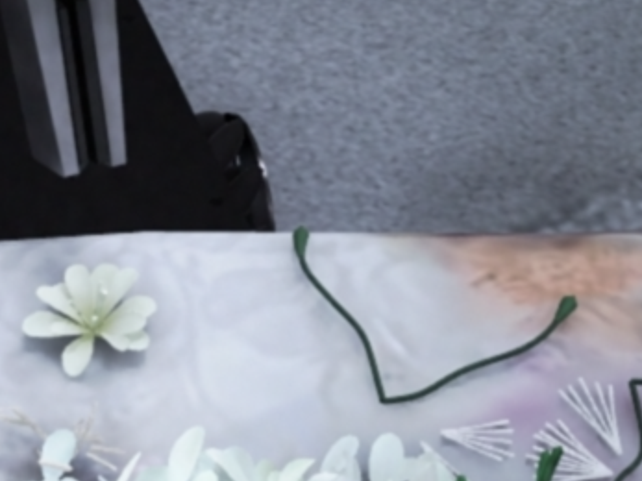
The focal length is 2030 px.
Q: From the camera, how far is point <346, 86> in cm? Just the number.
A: 196
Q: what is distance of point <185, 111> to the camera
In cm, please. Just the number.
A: 148
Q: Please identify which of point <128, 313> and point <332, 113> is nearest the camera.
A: point <128, 313>
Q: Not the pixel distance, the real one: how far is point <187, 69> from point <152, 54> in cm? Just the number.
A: 42
